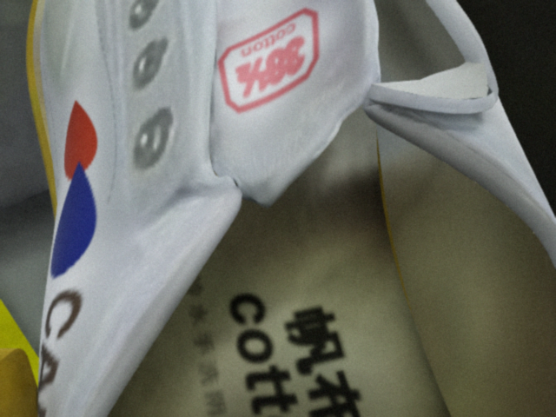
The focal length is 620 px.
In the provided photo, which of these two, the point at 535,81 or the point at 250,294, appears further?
the point at 535,81

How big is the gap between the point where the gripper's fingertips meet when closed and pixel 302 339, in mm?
39

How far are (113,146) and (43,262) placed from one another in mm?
288

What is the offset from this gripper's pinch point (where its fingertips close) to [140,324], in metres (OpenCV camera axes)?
(-0.019, -0.011, -0.019)

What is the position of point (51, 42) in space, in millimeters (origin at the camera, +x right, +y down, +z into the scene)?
(-57, -42, 155)

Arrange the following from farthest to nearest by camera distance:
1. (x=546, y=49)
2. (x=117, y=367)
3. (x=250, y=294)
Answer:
(x=546, y=49), (x=250, y=294), (x=117, y=367)

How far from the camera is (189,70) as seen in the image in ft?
0.311

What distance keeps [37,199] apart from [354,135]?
30.9cm

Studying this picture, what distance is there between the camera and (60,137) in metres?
0.143

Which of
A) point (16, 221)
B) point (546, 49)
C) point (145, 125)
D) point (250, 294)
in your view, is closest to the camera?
point (145, 125)

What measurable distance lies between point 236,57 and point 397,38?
4.7 centimetres

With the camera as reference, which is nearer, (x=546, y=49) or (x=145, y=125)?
(x=145, y=125)

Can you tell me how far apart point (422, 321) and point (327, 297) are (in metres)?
0.021

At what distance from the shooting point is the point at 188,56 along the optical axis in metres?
0.097

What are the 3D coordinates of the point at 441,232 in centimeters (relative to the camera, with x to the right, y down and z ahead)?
(3.2, 0.5, 12.3)

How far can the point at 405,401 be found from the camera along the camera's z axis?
0.128 meters

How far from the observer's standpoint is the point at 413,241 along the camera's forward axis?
0.436 ft

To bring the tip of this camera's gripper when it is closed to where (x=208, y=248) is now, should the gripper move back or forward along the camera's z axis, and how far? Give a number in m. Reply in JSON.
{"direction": "back", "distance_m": 0.017}

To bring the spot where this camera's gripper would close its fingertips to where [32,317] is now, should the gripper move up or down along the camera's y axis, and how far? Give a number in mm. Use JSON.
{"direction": "down", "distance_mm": 34}

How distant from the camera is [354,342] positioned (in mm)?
134

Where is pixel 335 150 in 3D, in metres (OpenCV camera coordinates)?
(0.015, -0.015, 0.157)

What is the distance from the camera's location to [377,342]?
0.134 metres

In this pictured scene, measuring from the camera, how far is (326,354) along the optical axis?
0.133m

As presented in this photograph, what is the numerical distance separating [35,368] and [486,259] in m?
0.222

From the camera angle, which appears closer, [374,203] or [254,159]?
[254,159]

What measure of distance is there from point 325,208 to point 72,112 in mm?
61

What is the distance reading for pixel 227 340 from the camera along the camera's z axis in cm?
13.5
